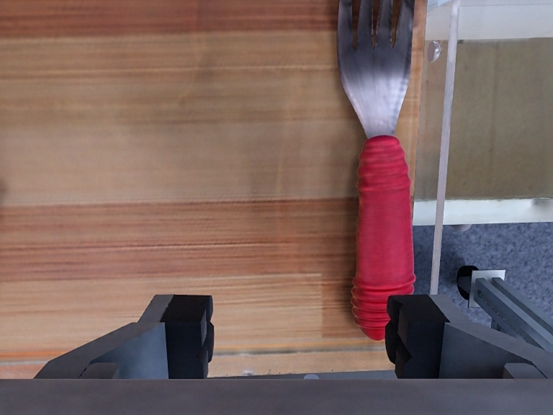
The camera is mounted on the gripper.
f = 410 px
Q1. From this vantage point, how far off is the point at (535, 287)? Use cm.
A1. around 72.8 cm

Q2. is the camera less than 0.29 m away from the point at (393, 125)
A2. yes

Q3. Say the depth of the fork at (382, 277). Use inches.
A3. around 5.8 in

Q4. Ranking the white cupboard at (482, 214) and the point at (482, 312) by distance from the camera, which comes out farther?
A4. the point at (482, 312)

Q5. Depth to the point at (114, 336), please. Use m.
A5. around 0.087 m

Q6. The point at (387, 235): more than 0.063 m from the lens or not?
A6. yes

